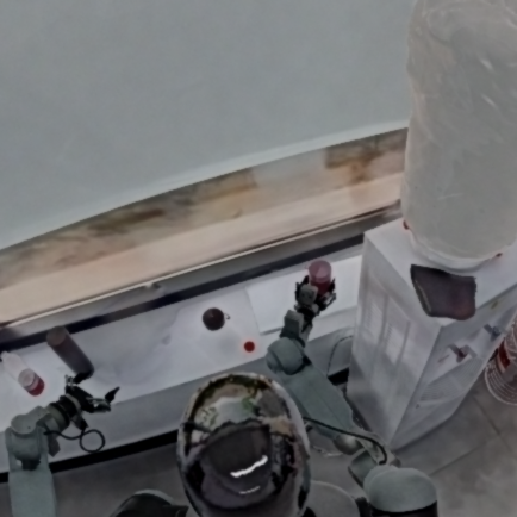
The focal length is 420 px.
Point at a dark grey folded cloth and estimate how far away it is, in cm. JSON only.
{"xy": [438, 286], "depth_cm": 77.3}
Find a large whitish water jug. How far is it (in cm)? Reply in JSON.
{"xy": [503, 64], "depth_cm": 47.2}
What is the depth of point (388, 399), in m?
1.105
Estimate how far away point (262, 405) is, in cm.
35.1
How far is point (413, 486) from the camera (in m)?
0.546
